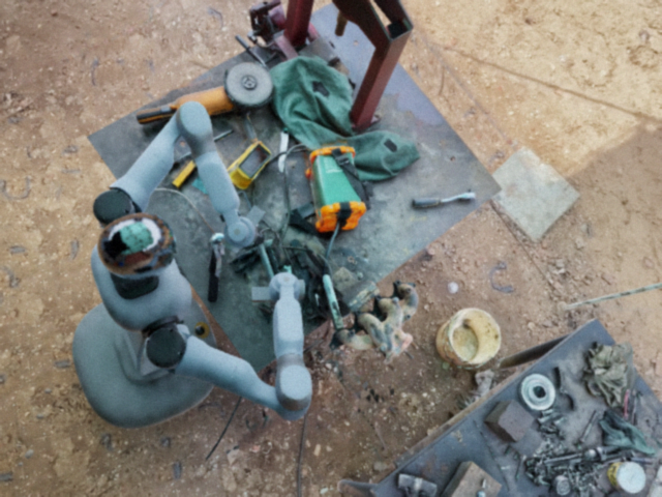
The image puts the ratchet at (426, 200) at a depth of 2.31 m.
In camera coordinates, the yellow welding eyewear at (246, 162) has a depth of 2.18 m.
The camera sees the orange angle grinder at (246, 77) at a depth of 2.24 m.
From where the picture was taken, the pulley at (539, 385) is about 2.13 m away.
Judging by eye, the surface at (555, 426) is 2.11 m from the camera.
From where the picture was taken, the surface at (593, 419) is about 2.13 m away.
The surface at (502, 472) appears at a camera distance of 2.04 m.
